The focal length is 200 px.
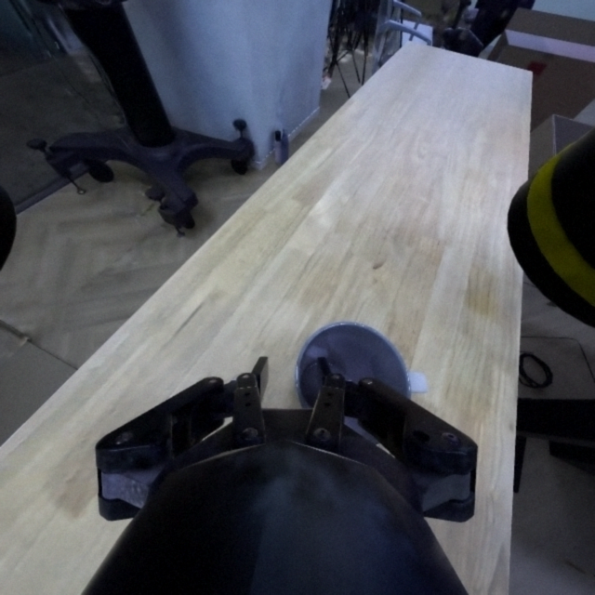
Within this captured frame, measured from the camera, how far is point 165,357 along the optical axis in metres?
0.265

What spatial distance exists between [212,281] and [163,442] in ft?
0.883

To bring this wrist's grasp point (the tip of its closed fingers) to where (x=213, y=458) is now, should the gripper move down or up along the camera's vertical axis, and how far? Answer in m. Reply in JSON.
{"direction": "up", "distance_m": 0.026}

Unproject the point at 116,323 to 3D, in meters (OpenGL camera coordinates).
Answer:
(-0.861, -0.122, -0.967)

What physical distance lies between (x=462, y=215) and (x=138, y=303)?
51.03 inches

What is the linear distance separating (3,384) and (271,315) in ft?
4.284

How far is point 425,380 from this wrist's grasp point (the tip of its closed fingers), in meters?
0.115

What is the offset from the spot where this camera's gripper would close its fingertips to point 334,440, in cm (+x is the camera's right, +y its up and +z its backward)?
(1.6, 1.2, 10.5)

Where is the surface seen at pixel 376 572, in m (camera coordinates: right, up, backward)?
(0.010, -0.034, -0.025)

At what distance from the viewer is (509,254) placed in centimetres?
37.9

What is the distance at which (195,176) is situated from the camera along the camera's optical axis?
1452 millimetres

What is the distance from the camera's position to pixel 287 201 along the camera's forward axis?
15.96 inches

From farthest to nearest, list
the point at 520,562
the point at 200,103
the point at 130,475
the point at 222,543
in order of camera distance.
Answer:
the point at 200,103 > the point at 520,562 > the point at 130,475 > the point at 222,543

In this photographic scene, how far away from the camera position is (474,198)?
444 millimetres

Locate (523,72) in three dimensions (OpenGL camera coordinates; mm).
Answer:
(895, 891, -802)

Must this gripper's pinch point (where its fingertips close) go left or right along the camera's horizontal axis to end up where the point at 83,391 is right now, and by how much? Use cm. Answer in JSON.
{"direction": "left", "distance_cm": 25.2}

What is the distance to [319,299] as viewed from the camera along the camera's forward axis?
0.314m

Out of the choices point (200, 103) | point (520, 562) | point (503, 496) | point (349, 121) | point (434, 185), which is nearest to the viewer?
point (503, 496)

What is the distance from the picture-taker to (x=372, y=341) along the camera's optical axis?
0.571ft

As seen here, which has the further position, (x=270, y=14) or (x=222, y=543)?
(x=270, y=14)

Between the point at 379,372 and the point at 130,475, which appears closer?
the point at 130,475

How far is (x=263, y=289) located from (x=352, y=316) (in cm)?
14.3

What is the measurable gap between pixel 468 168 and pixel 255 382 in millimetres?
679

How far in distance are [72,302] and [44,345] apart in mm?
211

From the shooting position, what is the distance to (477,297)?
0.334 meters

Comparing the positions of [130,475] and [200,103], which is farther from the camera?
[200,103]

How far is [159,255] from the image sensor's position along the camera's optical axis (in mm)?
1146
